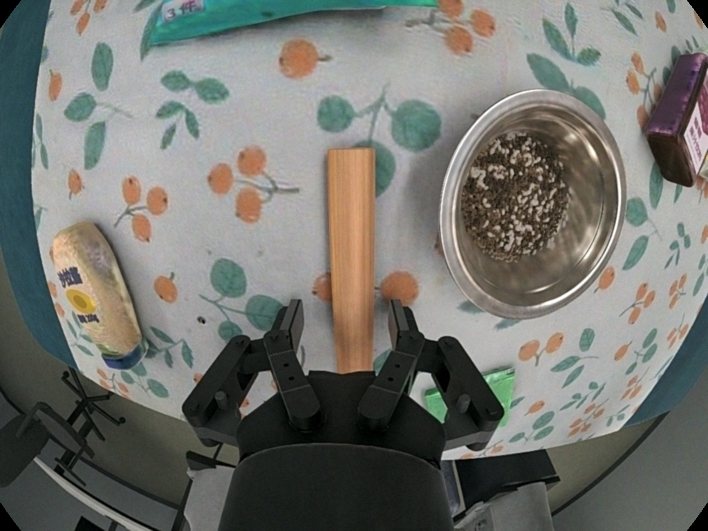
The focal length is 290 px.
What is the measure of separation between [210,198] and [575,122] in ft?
0.75

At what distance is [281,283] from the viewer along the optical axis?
0.660 feet

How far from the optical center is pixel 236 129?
0.520ft

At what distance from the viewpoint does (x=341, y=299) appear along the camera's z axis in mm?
177

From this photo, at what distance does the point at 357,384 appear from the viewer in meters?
0.12

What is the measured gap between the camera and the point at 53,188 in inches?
6.54

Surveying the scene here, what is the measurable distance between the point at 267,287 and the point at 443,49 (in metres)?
0.20

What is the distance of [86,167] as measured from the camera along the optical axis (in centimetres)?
16.2

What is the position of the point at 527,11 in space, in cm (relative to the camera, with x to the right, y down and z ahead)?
(11.5, -16.9, 11.8)

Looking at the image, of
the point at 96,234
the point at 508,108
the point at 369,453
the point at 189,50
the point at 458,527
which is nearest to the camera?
the point at 369,453

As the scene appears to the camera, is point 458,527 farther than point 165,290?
Yes

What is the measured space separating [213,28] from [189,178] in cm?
10.2

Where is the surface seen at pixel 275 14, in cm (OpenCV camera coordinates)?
(-4.3, -13.9, 11.7)

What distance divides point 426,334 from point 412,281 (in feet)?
0.16

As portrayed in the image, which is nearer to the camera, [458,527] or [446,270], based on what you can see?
[446,270]

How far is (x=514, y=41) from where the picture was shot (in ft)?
0.42

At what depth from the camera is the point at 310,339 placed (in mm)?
220
